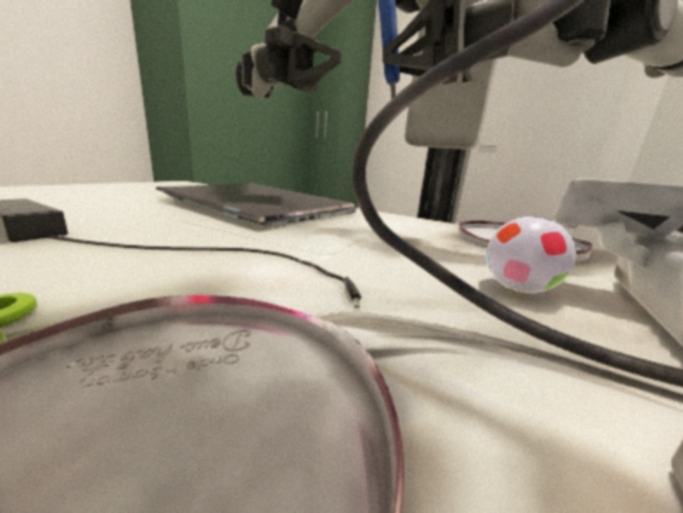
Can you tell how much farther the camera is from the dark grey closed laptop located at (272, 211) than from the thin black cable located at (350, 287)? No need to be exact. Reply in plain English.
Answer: Compared with the thin black cable located at (350, 287), the dark grey closed laptop located at (272, 211) is farther from the lens by 21 cm.
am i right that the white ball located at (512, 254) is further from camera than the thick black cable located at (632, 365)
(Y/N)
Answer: Y
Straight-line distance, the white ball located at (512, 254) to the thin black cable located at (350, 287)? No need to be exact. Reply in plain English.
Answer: The real-world distance between the white ball located at (512, 254) and the thin black cable located at (350, 287) is approximately 14 cm.
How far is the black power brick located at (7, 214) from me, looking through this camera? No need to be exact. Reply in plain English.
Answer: Measured from the camera, the black power brick located at (7, 214) is 28 cm away.
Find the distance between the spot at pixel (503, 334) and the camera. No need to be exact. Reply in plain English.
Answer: The spot at pixel (503, 334) lies at roughly 19 cm from the camera.
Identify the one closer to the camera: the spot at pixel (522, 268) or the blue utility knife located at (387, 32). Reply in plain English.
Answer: Of the spot at pixel (522, 268) and the blue utility knife located at (387, 32), the one in front from the camera's view is the spot at pixel (522, 268).
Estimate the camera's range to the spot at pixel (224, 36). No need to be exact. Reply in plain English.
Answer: From where the picture was taken, the spot at pixel (224, 36) is about 160 cm away.
